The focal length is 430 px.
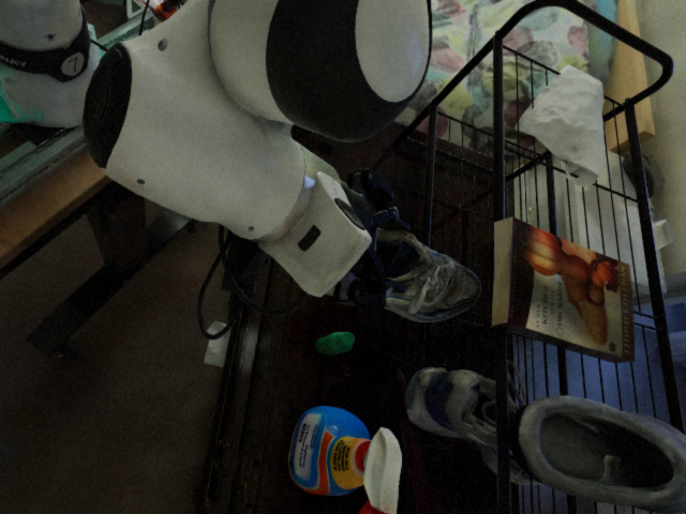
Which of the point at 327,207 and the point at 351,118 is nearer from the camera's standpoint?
the point at 351,118

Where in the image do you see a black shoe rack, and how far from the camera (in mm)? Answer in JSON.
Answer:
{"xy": [497, 165], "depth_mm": 576}

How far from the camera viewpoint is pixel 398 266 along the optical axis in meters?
0.535

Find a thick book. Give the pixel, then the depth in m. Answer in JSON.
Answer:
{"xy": [556, 295], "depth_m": 0.508}

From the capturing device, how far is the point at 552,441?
441mm

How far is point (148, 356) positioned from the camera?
134.0 cm

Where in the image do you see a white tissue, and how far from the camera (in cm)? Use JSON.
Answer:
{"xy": [576, 91], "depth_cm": 67.0}

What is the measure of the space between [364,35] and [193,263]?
1380 mm

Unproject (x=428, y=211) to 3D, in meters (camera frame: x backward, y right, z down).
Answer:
(-0.727, 0.144, -0.077)

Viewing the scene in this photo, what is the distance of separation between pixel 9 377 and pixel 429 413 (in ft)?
3.999

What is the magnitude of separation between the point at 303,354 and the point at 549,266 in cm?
40.3

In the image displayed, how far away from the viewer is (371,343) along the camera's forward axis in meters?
0.773

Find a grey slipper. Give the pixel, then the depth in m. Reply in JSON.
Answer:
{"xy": [654, 453], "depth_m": 0.498}

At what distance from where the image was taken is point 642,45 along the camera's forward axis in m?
0.642

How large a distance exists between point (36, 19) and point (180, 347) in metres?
1.081

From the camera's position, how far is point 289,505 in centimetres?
64.2

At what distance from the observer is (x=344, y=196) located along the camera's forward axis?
34.6cm

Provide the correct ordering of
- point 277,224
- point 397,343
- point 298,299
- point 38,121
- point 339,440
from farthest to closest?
1. point 397,343
2. point 38,121
3. point 339,440
4. point 298,299
5. point 277,224

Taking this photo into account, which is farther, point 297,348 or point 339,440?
point 297,348

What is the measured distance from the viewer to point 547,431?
443 millimetres

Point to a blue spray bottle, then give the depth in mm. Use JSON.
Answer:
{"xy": [331, 448], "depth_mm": 540}

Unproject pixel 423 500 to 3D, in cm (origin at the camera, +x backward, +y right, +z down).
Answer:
(-52.0, 9.7, 29.4)
